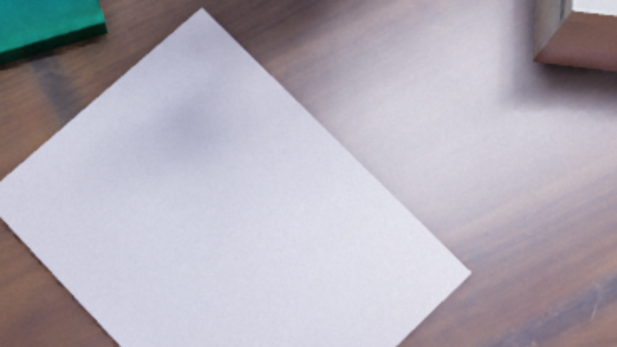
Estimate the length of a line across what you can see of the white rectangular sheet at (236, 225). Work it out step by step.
Actual size ≈ 21.5 cm
Edges: (117, 341), (331, 135)
Size in the image = √((331 − 117)² + (341 − 135)²) = 297 px
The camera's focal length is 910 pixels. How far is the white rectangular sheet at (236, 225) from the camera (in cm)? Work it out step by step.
Depth = focal length × actual size / size in the image = 910 × 21.5 / 297 = 65.9 cm
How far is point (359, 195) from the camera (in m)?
0.65
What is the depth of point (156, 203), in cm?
65.2
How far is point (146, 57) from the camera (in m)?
0.67
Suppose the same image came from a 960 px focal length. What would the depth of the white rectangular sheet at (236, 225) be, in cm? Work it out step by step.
Depth = focal length × actual size / size in the image = 960 × 21.5 / 297 = 69.5 cm
